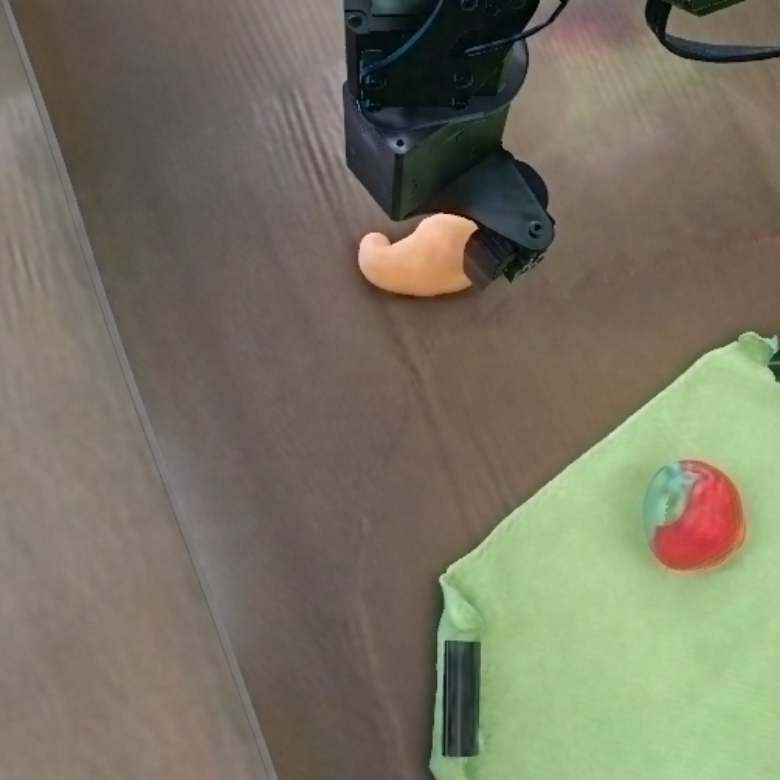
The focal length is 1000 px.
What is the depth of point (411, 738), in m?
0.40
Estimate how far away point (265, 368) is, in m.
0.43
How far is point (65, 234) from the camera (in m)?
0.30
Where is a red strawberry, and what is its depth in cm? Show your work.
Position in the image: (684, 540)
Endpoints: (683, 459), (702, 569)
Apparent size = √((702 − 683)² + (569 − 459)²) = 112 px
True size ≈ 4.4 cm
Distance from the camera = focal length × true size ÷ apparent size = 1000 × 4.4 ÷ 112 = 39.3 cm
